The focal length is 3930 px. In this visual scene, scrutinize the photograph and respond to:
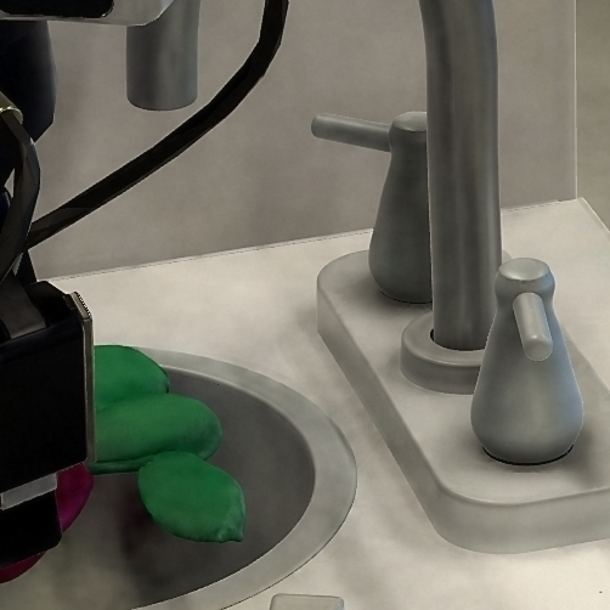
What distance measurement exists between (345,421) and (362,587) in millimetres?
90

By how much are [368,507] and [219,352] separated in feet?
0.332

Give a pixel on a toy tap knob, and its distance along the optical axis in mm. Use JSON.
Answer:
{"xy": [536, 430], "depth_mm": 1015}

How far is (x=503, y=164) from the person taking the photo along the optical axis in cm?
119.2

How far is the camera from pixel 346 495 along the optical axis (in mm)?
1041

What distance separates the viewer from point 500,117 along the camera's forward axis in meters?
1.184

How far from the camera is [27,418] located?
3.169ft

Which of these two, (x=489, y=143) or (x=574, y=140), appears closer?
(x=489, y=143)

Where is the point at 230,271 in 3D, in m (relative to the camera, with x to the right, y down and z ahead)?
(-0.022, -0.010, 1.167)

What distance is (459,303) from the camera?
3.471 feet

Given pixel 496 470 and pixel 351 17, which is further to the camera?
pixel 351 17

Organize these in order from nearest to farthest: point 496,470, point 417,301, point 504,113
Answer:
point 496,470 → point 417,301 → point 504,113

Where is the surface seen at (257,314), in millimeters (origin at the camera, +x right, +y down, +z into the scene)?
(-14, 3, 1141)

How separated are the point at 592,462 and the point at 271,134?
0.191 m

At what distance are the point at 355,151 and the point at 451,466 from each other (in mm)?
178

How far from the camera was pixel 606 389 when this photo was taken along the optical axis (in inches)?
41.65

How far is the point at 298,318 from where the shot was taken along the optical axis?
1.137 m

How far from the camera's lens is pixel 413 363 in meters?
1.064
